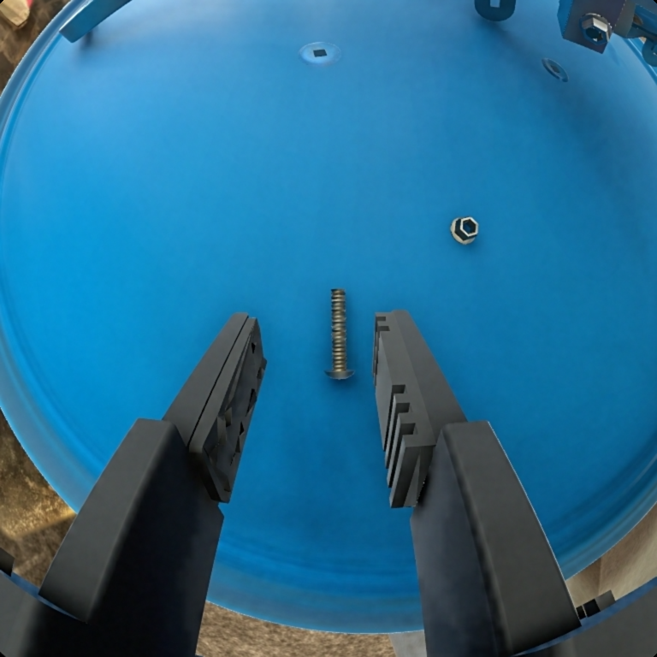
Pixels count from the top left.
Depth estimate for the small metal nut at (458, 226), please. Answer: 10 centimeters from the camera.
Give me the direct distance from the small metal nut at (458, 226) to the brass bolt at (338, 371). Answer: I get 6 centimeters.
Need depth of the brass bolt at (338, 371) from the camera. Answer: 10 centimeters or so.
